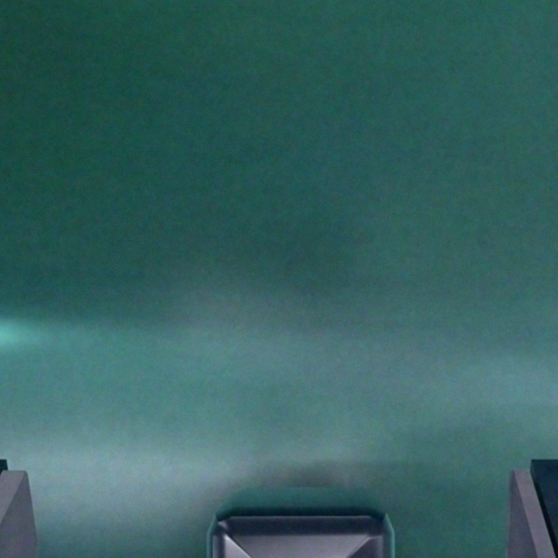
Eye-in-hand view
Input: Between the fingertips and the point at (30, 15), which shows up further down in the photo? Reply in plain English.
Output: The fingertips are further down in the photo.
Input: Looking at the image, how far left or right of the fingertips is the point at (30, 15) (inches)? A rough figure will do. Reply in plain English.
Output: Something like 2 inches to the left.
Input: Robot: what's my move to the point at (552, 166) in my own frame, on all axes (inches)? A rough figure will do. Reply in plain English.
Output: Looks like 2 inches to the right, 1 inch up and 4 inches forward.
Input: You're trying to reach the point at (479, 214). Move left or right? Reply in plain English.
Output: From what I can see, right.
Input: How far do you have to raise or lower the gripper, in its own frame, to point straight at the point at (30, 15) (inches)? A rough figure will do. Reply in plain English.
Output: You need 2 inches up.
